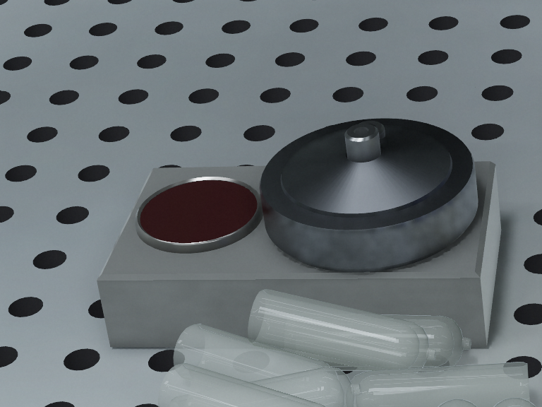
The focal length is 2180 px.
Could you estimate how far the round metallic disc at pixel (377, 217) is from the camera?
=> roughly 23 inches
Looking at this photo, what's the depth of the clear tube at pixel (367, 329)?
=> roughly 22 inches
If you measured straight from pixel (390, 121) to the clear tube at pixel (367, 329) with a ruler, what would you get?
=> roughly 3 inches
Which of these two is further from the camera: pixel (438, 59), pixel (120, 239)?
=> pixel (438, 59)
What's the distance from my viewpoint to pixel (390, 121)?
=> roughly 24 inches
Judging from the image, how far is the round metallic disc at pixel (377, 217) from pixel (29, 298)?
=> roughly 5 inches
